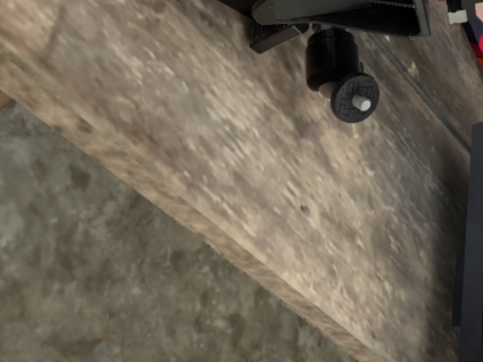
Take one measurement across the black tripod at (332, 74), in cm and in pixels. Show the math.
Real span ~ 3.0 cm
Edge pixels: (308, 87), (360, 60)
Apparent span = sqrt((360 - 308)**2 + (87 - 60)**2) = 59 px
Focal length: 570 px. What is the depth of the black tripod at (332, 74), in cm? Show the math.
Distance from the camera = focal length * real span / apparent span = 570 * 3.0 / 59 = 29.0 cm
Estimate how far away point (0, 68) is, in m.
0.208
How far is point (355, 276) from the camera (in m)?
0.307
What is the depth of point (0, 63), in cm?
20.5
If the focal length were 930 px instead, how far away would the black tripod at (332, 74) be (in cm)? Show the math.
Distance from the camera = focal length * real span / apparent span = 930 * 3.0 / 59 = 47.3 cm
